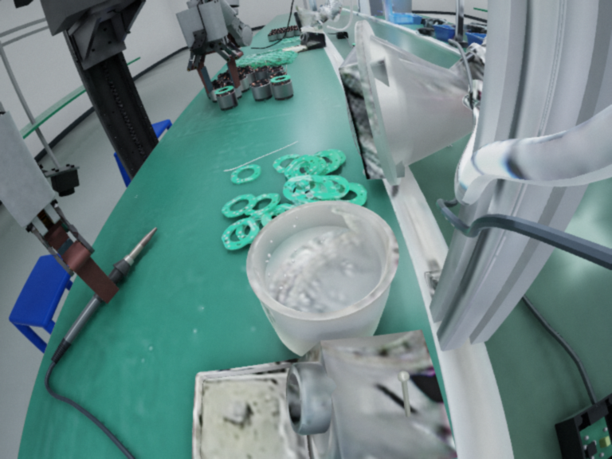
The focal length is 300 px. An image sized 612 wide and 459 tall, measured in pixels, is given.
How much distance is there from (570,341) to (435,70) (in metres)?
0.28

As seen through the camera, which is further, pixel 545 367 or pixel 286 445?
pixel 545 367

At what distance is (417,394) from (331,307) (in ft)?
0.22

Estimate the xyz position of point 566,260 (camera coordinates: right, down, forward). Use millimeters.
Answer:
(280, 33, 232)

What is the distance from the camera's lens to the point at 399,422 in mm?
111

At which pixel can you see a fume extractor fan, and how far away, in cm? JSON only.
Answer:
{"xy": [378, 78], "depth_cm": 22.0}

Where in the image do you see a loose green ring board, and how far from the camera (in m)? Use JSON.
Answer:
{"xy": [298, 191], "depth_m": 0.317}

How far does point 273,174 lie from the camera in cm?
38.1

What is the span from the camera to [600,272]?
0.681 ft

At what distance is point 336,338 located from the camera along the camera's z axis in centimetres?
16.0

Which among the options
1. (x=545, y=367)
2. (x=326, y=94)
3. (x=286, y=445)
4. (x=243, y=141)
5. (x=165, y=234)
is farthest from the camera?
(x=326, y=94)

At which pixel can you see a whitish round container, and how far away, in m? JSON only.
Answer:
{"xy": [306, 287], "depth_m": 0.179}

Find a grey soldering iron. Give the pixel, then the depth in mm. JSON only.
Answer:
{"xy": [82, 318], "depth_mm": 243}

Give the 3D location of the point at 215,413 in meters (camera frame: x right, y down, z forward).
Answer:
(-0.061, 0.124, 0.167)

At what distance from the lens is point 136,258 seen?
309 millimetres

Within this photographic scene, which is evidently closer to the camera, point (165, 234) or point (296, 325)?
point (296, 325)

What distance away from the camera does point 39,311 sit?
2.102 ft

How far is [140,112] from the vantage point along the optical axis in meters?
0.78

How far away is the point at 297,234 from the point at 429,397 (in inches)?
5.28

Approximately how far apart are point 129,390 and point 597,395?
1.311 feet

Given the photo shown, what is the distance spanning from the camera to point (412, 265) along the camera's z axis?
246 millimetres
